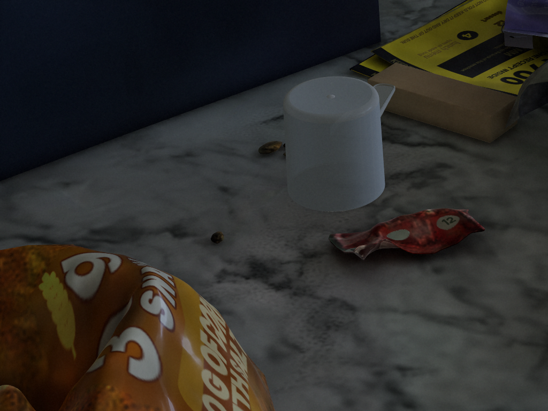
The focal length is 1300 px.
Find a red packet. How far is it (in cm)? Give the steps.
Pixel: (414, 233)
Edges: (342, 251), (476, 221)
Apparent size = sqrt((476 - 342)**2 + (251 - 221)**2) = 137 px
True size ~ 5.9 cm
Distance from the camera = focal length * true size / apparent size = 1300 * 5.9 / 137 = 56.0 cm
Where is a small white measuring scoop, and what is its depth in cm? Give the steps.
Pixel: (344, 112)
Edges: (326, 211), (341, 76)
Apparent size = sqrt((341 - 326)**2 + (211 - 76)**2) = 136 px
True size ~ 6.3 cm
Distance from the camera = focal length * true size / apparent size = 1300 * 6.3 / 136 = 60.2 cm
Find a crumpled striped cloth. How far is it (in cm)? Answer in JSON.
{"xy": [531, 99], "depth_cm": 64.0}
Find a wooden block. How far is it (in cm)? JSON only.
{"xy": [424, 105], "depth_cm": 65.0}
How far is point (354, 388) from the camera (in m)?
0.481
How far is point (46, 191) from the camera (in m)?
0.626
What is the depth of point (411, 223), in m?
0.554
